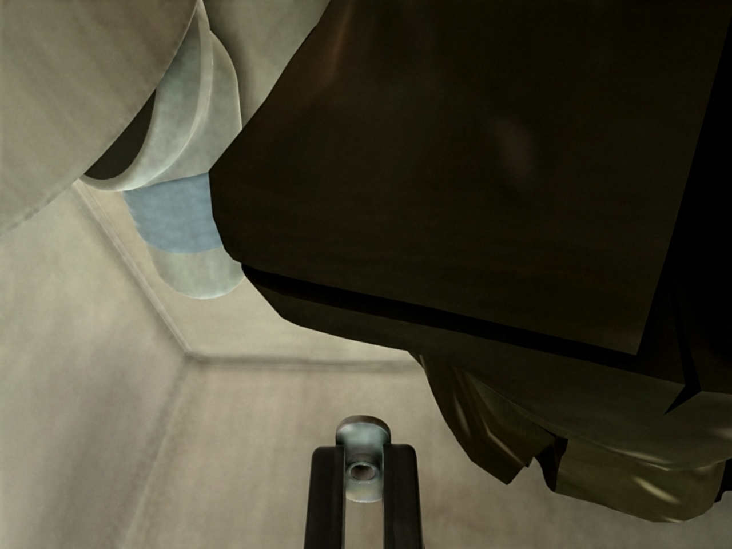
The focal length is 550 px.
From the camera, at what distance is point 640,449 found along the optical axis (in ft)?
0.243

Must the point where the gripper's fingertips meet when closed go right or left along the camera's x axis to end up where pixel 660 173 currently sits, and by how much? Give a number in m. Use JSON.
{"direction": "right", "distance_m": 0.026}

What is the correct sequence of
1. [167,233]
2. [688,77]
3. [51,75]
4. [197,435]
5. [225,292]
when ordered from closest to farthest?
1. [688,77]
2. [51,75]
3. [167,233]
4. [225,292]
5. [197,435]

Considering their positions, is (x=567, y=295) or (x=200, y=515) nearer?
(x=567, y=295)

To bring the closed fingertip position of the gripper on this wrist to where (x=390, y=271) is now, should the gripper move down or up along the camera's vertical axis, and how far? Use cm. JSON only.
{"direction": "up", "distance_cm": 4.2}

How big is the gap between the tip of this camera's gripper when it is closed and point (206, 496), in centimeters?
16.4

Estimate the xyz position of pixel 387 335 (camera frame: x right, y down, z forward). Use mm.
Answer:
(3, 7, 67)

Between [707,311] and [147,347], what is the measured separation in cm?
23.3

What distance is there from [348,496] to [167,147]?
8.4 cm

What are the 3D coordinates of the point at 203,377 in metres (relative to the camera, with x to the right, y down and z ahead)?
(-0.084, 0.053, 0.283)

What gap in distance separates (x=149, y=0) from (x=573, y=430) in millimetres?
85

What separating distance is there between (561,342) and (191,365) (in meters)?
0.253

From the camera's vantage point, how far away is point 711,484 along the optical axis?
0.340 feet

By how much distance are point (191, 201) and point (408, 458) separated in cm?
8.8

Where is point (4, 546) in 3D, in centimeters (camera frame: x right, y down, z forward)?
(-11.8, 8.9, 17.9)

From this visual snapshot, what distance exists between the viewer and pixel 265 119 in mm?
65

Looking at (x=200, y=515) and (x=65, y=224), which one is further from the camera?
(x=200, y=515)

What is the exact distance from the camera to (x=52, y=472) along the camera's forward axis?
19.7cm

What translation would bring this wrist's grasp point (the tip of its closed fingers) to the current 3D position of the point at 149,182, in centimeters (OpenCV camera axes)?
(-5.5, -6.5, 2.6)

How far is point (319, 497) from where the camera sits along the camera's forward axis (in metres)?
0.099

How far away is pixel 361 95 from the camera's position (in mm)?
61

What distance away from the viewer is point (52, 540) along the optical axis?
0.200 metres

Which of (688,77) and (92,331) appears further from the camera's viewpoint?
(92,331)

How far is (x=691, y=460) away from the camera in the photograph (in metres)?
0.075

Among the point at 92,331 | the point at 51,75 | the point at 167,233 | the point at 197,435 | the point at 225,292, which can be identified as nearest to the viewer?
the point at 51,75

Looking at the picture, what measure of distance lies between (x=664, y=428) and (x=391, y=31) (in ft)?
0.188

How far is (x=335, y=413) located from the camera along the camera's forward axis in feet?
0.869
